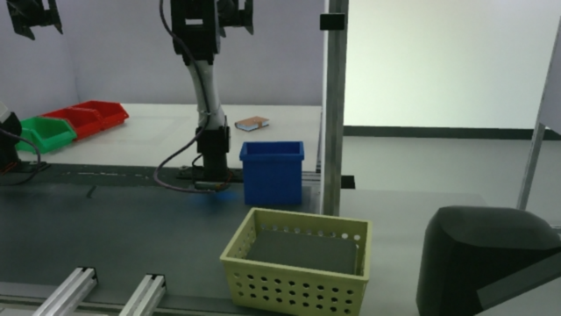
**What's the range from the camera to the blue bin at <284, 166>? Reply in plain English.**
It's about 33.6 in away.

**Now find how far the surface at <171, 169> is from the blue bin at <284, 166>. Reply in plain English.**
I get 15.6 in.

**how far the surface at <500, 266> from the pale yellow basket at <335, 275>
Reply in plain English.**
Just about 7.6 in.

